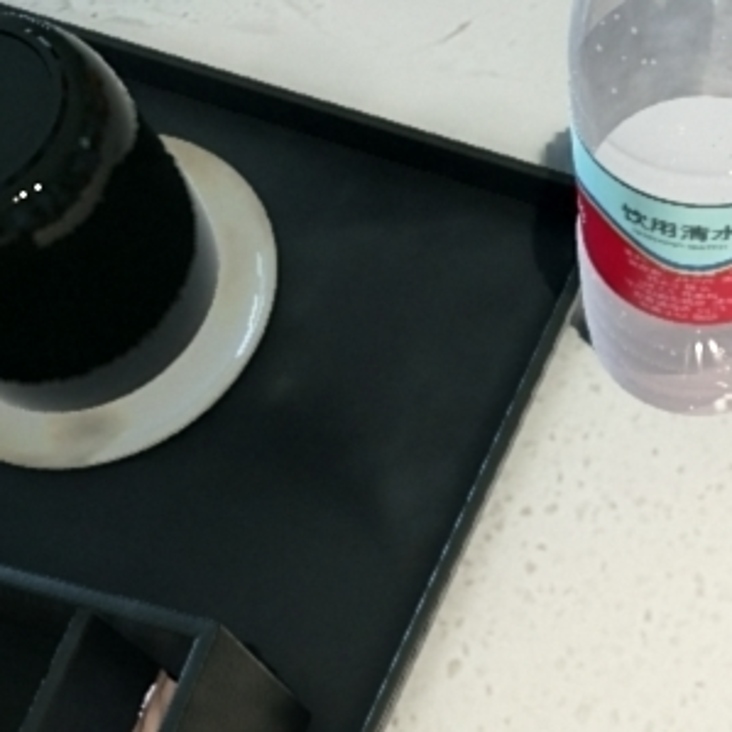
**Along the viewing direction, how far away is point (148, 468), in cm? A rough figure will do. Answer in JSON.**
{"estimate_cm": 41}

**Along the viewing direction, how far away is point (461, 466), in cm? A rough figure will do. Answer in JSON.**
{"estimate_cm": 39}

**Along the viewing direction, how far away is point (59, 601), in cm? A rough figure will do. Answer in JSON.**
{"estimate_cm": 32}

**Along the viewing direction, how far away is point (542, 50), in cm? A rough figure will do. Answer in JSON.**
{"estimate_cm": 46}

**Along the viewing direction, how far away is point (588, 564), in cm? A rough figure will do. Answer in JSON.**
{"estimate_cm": 38}

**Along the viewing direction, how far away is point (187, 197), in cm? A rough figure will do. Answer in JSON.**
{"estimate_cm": 40}

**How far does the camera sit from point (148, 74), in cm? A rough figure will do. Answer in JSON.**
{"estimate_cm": 47}

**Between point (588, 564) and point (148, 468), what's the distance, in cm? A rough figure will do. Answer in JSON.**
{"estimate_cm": 13}

